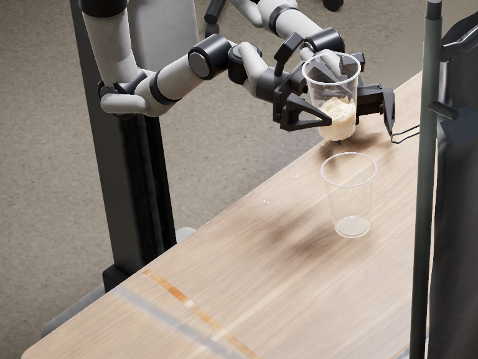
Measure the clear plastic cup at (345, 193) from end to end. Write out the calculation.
True size ≈ 14.3 cm
Edge pixels: (341, 236), (350, 152)
Apparent size = √((350 − 341)² + (236 − 152)²) = 84 px
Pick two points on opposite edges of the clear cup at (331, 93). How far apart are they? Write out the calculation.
True size ≈ 14.3 cm
Edge pixels: (331, 52), (331, 139)
Apparent size = 139 − 52 = 87 px
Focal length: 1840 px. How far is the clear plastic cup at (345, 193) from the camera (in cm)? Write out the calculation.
Depth = focal length × true size ÷ apparent size = 1840 × 14.3 ÷ 84 = 313.2 cm
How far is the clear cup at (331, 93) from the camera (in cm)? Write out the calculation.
Depth = focal length × true size ÷ apparent size = 1840 × 14.3 ÷ 87 = 302.4 cm
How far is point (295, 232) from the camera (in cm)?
313.2
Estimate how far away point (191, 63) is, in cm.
312.7
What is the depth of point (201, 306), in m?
3.00
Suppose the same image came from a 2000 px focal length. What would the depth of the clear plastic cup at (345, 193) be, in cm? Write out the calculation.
Depth = focal length × true size ÷ apparent size = 2000 × 14.3 ÷ 84 = 340.5 cm
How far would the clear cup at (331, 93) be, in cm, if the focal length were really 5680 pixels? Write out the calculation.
Depth = focal length × true size ÷ apparent size = 5680 × 14.3 ÷ 87 = 933.6 cm
